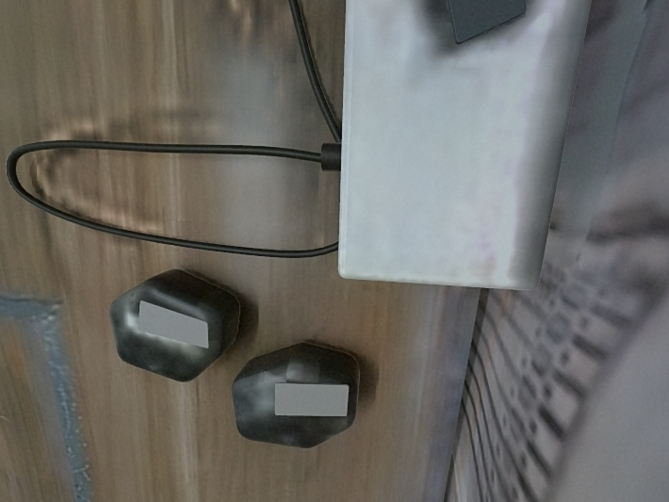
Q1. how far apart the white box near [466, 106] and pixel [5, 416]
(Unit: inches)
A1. about 14.9 inches

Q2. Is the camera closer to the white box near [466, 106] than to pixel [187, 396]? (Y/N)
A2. Y

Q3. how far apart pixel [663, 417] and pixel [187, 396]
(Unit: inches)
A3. about 8.8 inches

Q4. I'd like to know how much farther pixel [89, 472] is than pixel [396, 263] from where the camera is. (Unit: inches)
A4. about 4.7 inches

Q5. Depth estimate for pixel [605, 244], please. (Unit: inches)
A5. about 3.8 inches

